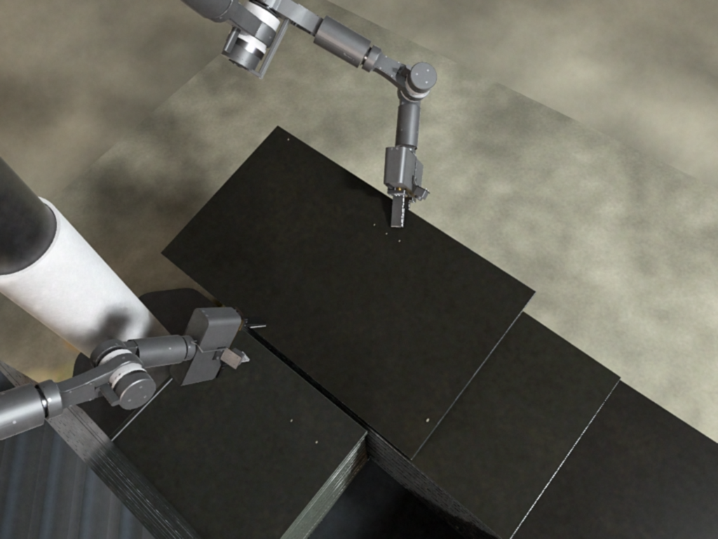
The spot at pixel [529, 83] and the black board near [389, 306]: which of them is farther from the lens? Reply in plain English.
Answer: Between the spot at pixel [529, 83] and the black board near [389, 306], the greater distance from the camera belongs to the spot at pixel [529, 83].
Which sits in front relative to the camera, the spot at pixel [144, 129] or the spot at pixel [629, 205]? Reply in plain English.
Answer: Out of the spot at pixel [144, 129] and the spot at pixel [629, 205], closest to the camera is the spot at pixel [629, 205].
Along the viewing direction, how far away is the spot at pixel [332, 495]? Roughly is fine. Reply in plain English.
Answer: Seen from the camera, the spot at pixel [332, 495] lies at a depth of 1.3 m.
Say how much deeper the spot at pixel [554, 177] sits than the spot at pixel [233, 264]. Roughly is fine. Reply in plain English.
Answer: Taking the spot at pixel [233, 264] as the reference, the spot at pixel [554, 177] is farther away by 0.8 m.
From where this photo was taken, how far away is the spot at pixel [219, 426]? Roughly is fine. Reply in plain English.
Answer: Along the camera's viewing axis, the spot at pixel [219, 426] is 1.1 m out.
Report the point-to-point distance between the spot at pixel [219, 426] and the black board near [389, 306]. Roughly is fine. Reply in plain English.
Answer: A string stretched from the spot at pixel [219, 426] to the black board near [389, 306] would measure 0.4 m.
